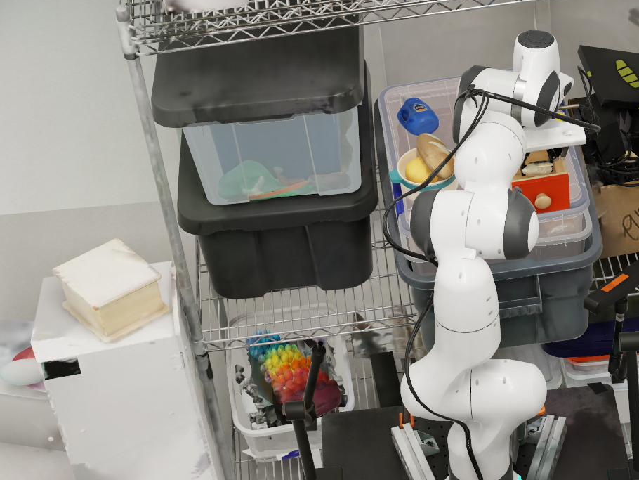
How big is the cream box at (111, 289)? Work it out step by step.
Actual size ≈ 19.9 cm
Edges: (91, 250), (132, 330)
Size in pixels = √((132 − 91)² + (330 − 250)²) = 90 px
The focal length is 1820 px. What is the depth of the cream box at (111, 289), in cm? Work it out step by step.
Distance from the camera = focal length × actual size ÷ size in pixels = 1820 × 19.9 ÷ 90 = 402.4 cm
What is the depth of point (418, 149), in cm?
370.9
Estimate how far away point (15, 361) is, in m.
4.590
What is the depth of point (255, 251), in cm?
394.3
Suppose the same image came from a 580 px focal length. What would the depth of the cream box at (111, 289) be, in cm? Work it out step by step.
Distance from the camera = focal length × actual size ÷ size in pixels = 580 × 19.9 ÷ 90 = 128.2 cm
